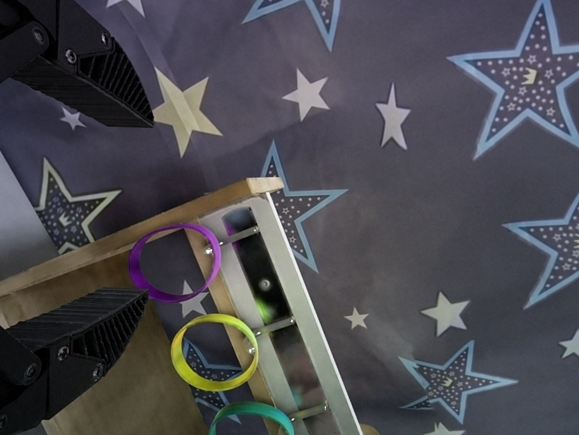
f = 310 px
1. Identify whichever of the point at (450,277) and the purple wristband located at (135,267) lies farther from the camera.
the point at (450,277)
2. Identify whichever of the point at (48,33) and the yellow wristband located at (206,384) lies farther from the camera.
the yellow wristband located at (206,384)
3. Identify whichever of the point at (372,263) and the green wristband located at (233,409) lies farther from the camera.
the point at (372,263)
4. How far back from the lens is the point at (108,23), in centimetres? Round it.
40 centimetres
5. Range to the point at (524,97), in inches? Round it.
16 inches
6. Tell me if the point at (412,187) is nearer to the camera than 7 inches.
no
